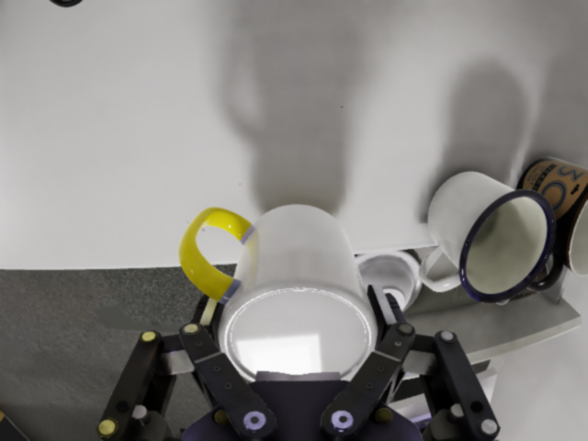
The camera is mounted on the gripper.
Q: I need to know: is the white mug at (303,308) nearer the camera than point (137,316) is?
A: yes
Q: Looking at this photo, is point (499,332) or point (285,156) farther from where the picture was taken?
A: point (499,332)
Q: Find the depth of point (180,160). Answer in millimetres.
A: approx. 242mm
Q: Point (424,336) and the white mug at (303,308): distance? Answer in millimetres.
A: approx. 57mm
Q: Tell me the distance from the viewpoint to point (424,336). Answer in millimetres.
A: approx. 123mm
Q: Depth to point (140,401), please. Answer in millimetres.
A: approx. 87mm
